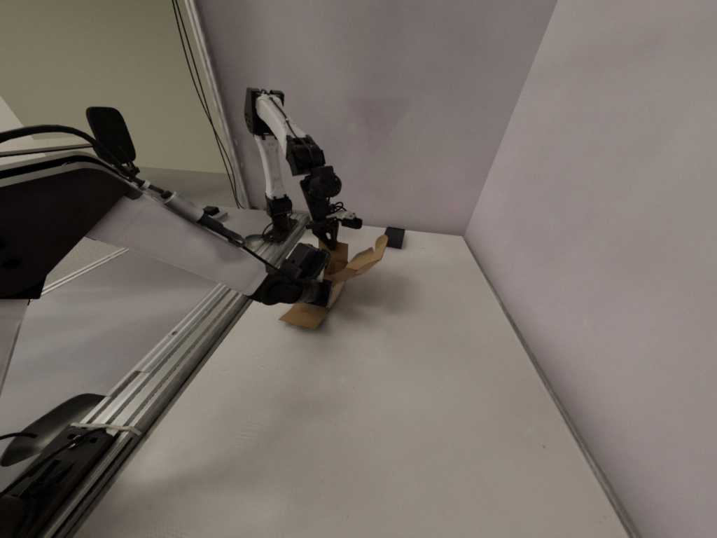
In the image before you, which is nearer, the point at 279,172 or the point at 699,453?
the point at 699,453

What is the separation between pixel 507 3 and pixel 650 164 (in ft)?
2.059

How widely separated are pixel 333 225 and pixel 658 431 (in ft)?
2.156

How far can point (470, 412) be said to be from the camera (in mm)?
383

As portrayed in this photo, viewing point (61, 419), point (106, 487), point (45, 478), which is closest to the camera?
point (45, 478)

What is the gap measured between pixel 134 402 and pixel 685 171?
2.994ft

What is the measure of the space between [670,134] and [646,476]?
19.24 inches

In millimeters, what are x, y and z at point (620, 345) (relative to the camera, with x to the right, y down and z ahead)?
(422, 124, 336)

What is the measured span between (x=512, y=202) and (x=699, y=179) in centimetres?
39.0

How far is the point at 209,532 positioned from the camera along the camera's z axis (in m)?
0.262

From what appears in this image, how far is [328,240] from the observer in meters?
0.622

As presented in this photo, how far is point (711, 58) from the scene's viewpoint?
272mm

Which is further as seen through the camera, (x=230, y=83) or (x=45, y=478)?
(x=230, y=83)

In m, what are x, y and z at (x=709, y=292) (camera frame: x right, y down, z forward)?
(0.427, 0.029, 0.253)

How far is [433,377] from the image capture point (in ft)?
1.413

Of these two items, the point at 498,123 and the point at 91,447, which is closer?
the point at 91,447

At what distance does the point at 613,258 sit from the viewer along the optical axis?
0.359m

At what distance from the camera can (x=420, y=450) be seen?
336 millimetres

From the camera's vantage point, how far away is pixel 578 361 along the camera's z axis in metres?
0.399

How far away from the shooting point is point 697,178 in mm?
273

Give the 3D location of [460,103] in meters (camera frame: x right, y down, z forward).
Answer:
(0.347, -0.565, 0.710)

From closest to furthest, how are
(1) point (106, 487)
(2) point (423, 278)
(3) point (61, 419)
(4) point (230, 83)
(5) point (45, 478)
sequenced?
(5) point (45, 478) → (1) point (106, 487) → (3) point (61, 419) → (2) point (423, 278) → (4) point (230, 83)

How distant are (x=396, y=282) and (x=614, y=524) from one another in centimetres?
54.1
